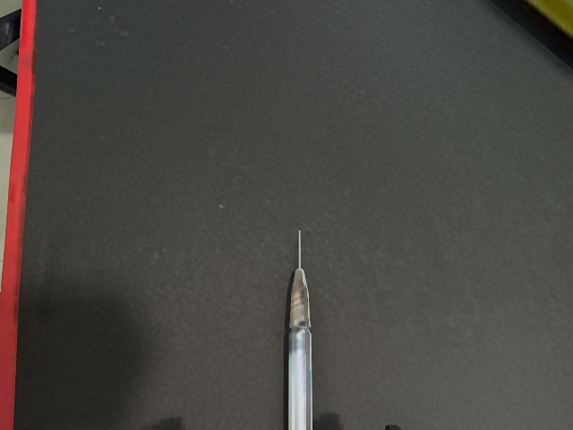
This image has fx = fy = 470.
Please tell me the depth of the spot at [78, 366] as seen from the camera.
From the viewpoint of this photo, the spot at [78, 366] is 0.141 meters away.

Now find how far the spot at [288, 29] is from the syringe at [298, 361].
The syringe at [298, 361] and the spot at [288, 29] sit about 0.123 meters from each other.

What depth would a depth sensor at the camera report for the syringe at [298, 361]?
The distance between the lens and the syringe at [298, 361] is 0.131 meters.

